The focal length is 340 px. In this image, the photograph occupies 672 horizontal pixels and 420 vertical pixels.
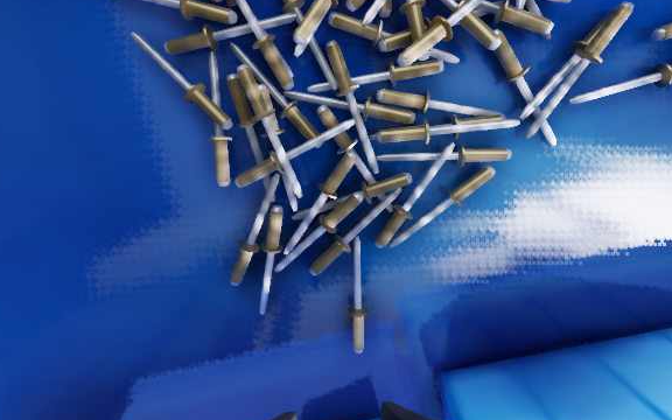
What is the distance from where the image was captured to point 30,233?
4.69 inches

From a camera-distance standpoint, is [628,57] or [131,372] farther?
[131,372]

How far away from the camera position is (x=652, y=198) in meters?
0.114

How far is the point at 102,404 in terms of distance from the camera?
137 mm

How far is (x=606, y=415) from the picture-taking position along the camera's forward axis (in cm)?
9.9

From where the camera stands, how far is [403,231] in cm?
11.7

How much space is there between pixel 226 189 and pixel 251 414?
0.295ft

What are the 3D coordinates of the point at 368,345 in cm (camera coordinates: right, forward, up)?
(1.2, 12.9, -5.0)

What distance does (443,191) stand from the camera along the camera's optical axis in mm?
114

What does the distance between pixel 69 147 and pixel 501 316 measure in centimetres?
16.1

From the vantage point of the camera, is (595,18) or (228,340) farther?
(228,340)

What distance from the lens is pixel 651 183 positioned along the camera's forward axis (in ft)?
0.368

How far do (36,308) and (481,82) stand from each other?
175 millimetres

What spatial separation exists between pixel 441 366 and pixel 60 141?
0.156 m

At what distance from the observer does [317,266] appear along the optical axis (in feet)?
0.376

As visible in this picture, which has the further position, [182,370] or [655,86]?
[182,370]

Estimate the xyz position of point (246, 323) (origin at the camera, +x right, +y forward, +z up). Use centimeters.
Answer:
(-3.3, 12.7, -4.1)

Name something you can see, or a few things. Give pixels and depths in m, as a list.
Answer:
- loose rivet [260, 110]: 0.095 m
